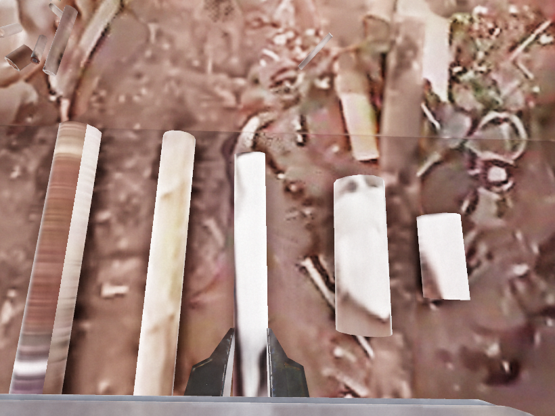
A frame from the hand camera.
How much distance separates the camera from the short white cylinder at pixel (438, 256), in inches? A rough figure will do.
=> 6 inches
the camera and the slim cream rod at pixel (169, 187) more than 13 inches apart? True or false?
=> false
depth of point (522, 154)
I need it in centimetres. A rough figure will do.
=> 20 centimetres
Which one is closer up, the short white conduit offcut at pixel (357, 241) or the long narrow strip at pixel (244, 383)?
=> the long narrow strip
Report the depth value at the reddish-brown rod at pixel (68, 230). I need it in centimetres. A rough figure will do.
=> 15 centimetres
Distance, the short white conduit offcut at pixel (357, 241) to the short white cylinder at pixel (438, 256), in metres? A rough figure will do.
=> 0.04 metres
